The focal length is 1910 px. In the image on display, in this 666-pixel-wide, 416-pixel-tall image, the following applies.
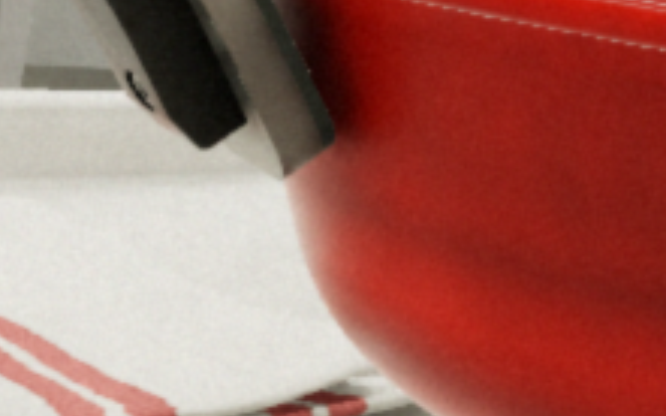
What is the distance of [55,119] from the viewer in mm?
565

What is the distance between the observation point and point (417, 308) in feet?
0.647

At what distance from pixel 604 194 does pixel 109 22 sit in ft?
0.169

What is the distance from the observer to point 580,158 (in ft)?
0.570

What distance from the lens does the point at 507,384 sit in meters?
0.192

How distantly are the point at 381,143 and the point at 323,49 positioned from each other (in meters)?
0.012

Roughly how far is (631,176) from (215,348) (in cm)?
22.8

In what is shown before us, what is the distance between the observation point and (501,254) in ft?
0.605

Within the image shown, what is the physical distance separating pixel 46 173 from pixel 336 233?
1.206 feet

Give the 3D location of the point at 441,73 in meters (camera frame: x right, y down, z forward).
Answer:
(0.010, -0.013, 0.180)

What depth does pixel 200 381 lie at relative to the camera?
356mm

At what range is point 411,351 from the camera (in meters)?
0.202

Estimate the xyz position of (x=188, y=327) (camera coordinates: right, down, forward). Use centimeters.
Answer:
(-3.1, 2.5, 40.5)

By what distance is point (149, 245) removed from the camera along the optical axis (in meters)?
0.482

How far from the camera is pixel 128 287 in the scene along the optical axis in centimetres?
42.3

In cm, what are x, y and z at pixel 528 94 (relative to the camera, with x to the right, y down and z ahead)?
(1.8, -1.0, 17.4)

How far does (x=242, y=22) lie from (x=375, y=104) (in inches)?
0.63
